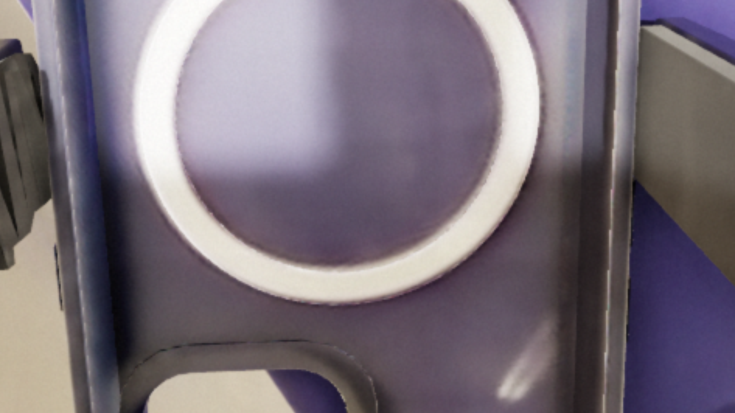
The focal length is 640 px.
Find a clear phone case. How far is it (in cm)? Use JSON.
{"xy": [390, 185], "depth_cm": 9.2}
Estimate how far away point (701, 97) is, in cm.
6.9
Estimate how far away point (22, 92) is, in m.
0.08
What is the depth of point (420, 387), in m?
0.10
